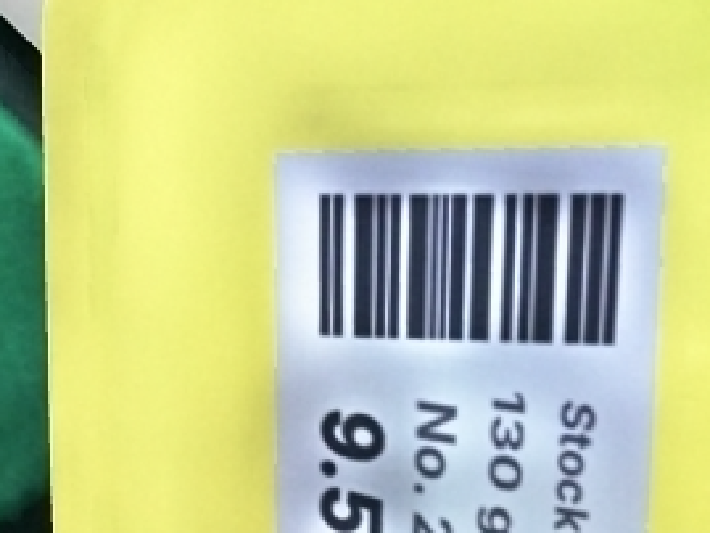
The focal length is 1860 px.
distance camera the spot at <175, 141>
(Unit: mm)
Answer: Roughly 154 millimeters from the viewpoint.
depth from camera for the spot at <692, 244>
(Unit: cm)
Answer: I'd say 13.8 centimeters.
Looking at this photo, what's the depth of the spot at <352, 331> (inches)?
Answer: About 6.0 inches.
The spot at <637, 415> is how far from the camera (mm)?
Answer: Approximately 143 millimeters.
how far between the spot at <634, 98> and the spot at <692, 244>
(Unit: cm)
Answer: Close to 1.2 centimeters.
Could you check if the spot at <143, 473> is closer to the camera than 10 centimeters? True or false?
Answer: False.
